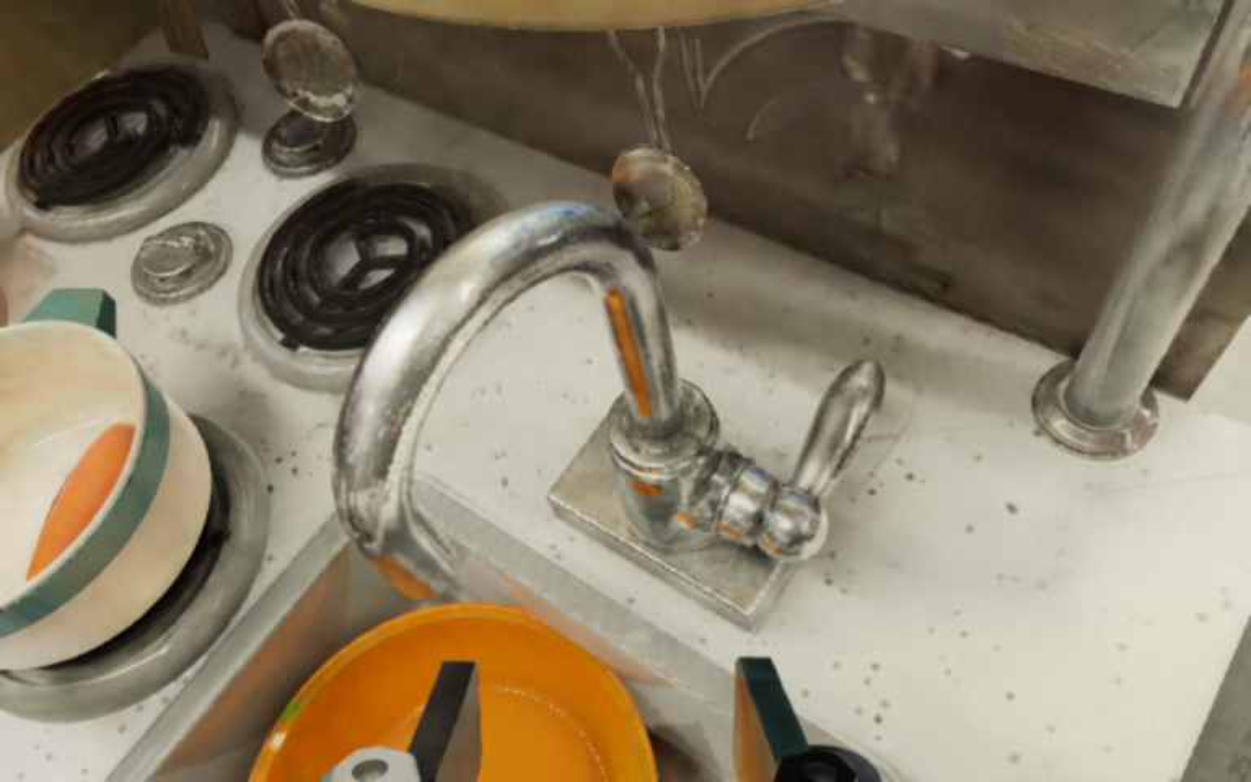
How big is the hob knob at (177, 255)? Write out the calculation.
Physical size ≈ 3.6 cm
Opposite edges: (142, 267), (214, 243)
Size in pixels = √((214 - 142)² + (267 - 243)²) = 76 px
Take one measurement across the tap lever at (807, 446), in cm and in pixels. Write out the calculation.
Physical size ≈ 6.5 cm
Opposite edges: (762, 550), (838, 376)
Size in pixels = √((838 - 762)² + (550 - 376)²) = 190 px
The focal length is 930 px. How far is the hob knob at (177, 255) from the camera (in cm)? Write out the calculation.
Depth = focal length · physical size / size in pixels = 930 · 3.6 / 76 = 44.1 cm
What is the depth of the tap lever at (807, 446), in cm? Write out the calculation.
Depth = focal length · physical size / size in pixels = 930 · 6.5 / 190 = 31.8 cm
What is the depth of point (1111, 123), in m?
0.28
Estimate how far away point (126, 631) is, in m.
0.35
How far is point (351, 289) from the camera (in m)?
0.44
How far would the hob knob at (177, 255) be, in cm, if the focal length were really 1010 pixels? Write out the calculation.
Depth = focal length · physical size / size in pixels = 1010 · 3.6 / 76 = 47.8 cm
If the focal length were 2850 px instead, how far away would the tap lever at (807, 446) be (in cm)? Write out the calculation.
Depth = focal length · physical size / size in pixels = 2850 · 6.5 / 190 = 97.5 cm
